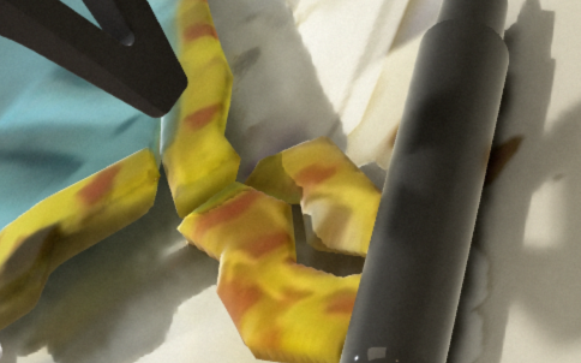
**Question:** i need the depth for the black marker pen located at (x=435, y=168)
Options: 270 millimetres | 546 millimetres
**Answer:** 546 millimetres

**Question:** Depth to the surface at (x=451, y=218), please.
Options: 3356 millimetres | 1823 millimetres | 538 millimetres | 990 millimetres
**Answer:** 538 millimetres

**Question:** How far away does the surface at (x=61, y=267) sit from the point where this was shot?
Options: 396 millimetres | 695 millimetres | 225 millimetres
**Answer:** 695 millimetres

**Question:** What's the depth to the surface at (x=263, y=279)?
Options: 891 millimetres | 358 millimetres | 565 millimetres | 226 millimetres
**Answer:** 565 millimetres

**Question:** How far is the surface at (x=521, y=30) from me, looking through this camera?
Options: 296 millimetres | 600 millimetres
**Answer:** 600 millimetres

**Question:** Along the viewing direction, how far away is the surface at (x=450, y=13)?
Options: 416 millimetres | 589 millimetres
**Answer:** 589 millimetres

